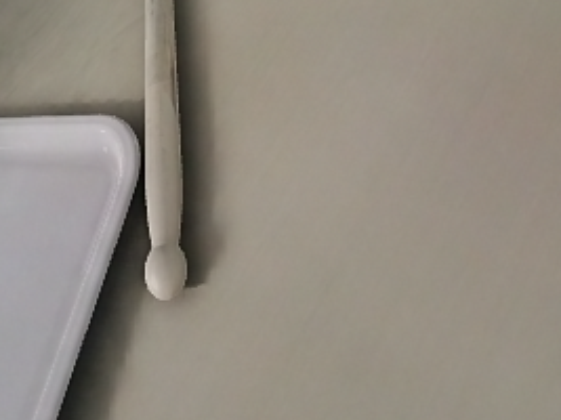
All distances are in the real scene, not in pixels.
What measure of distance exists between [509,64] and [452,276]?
2.93 inches

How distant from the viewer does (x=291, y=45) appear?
189 millimetres

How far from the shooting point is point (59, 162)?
217 mm

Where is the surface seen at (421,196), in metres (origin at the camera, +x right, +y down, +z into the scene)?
(0.045, -0.007, 0.150)

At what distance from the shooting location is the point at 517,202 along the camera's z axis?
139mm

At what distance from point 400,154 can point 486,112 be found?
3.2 cm

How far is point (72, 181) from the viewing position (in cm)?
21.0

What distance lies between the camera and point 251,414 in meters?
0.154

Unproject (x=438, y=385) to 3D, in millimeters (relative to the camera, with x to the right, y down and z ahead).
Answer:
(41, 42, 136)

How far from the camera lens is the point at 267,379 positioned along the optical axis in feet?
0.507

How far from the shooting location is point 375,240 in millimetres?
153

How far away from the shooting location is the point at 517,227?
0.137m

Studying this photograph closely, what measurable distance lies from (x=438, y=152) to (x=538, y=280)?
0.150ft

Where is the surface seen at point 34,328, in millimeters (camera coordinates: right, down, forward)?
(-94, 40, 192)

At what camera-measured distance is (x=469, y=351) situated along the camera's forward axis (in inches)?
5.33
